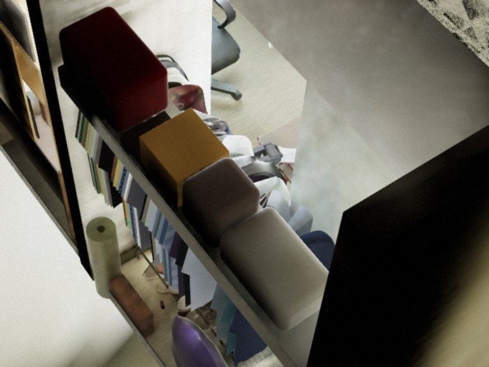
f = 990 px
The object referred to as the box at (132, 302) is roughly 0.34m long.
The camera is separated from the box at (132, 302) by 4.92m.
